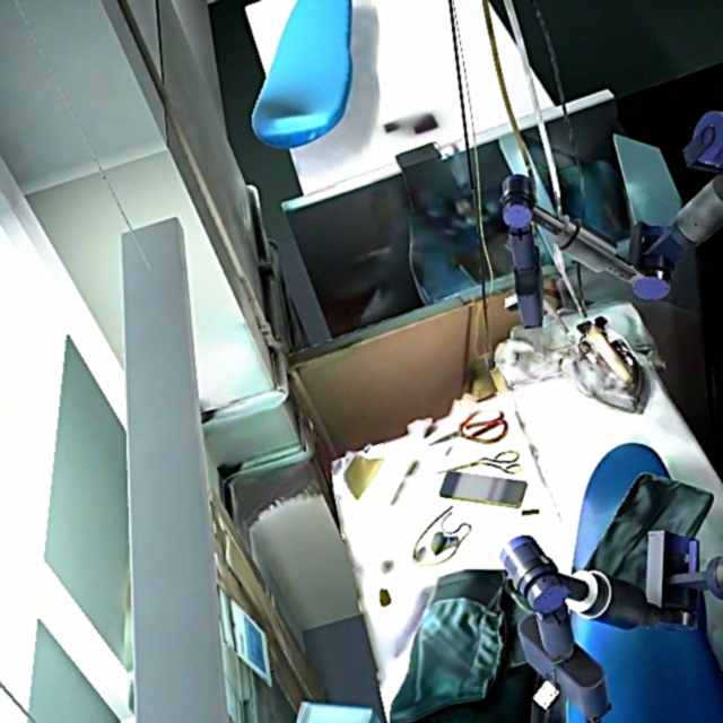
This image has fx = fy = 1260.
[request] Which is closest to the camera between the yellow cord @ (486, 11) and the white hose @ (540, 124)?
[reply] the yellow cord
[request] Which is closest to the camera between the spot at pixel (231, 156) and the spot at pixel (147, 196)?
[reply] the spot at pixel (147, 196)
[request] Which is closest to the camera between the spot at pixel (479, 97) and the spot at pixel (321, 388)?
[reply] the spot at pixel (321, 388)
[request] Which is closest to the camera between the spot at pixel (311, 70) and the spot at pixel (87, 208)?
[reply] the spot at pixel (87, 208)
